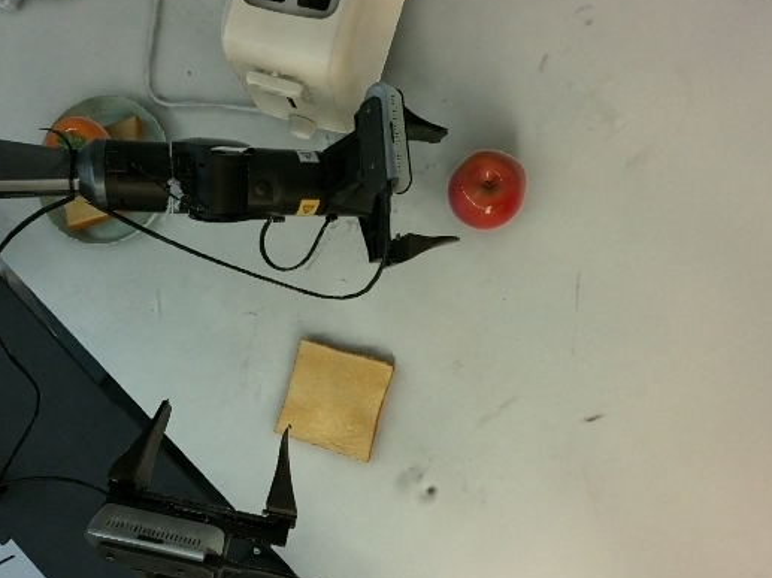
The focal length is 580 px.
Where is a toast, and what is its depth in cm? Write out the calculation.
Location: (318, 396)
Edge pixels: (321, 446), (348, 352)
Size in the image = sqrt((348 - 321)**2 + (446 - 352)**2) = 98 px
Physical size ~ 11.1 cm
Distance = focal length * physical size / size in the image = 580 * 11.1 / 98 = 65.7 cm
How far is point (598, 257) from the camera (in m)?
0.613
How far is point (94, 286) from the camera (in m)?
0.731
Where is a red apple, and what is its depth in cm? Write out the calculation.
Location: (502, 184)
Edge pixels: (460, 162), (514, 216)
Size in the image = sqrt((514 - 460)**2 + (216 - 162)**2) = 76 px
Physical size ~ 7.7 cm
Distance = focal length * physical size / size in the image = 580 * 7.7 / 76 = 58.8 cm
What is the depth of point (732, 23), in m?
0.590
